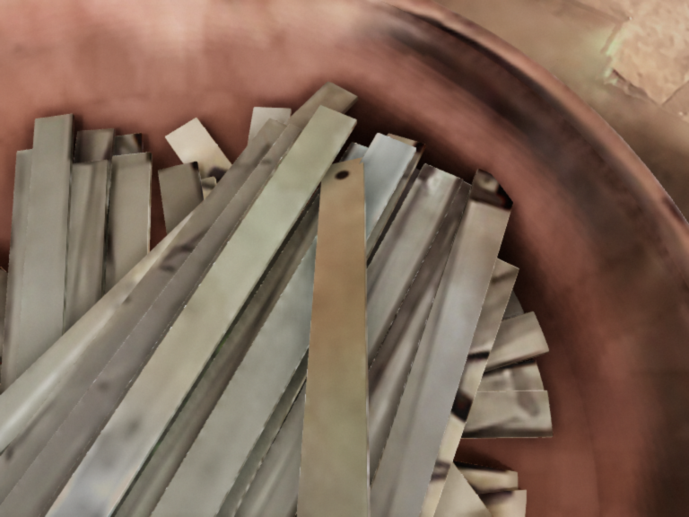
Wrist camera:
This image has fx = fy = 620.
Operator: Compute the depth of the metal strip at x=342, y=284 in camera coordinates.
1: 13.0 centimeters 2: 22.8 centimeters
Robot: 2
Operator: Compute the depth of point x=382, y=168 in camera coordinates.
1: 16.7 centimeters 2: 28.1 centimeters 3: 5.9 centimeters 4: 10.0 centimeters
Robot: 2
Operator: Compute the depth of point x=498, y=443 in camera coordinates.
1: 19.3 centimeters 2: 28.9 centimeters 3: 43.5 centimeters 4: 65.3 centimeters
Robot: 2
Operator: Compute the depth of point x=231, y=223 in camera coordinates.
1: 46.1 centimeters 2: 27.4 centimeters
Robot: 2
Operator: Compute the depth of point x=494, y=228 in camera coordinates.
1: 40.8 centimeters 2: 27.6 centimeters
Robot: 2
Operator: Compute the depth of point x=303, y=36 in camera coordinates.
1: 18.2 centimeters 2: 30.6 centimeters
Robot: 2
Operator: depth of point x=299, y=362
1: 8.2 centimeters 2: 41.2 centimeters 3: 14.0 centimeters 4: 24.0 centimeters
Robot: 4
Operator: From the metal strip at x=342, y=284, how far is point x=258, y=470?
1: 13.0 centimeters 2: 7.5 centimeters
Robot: 2
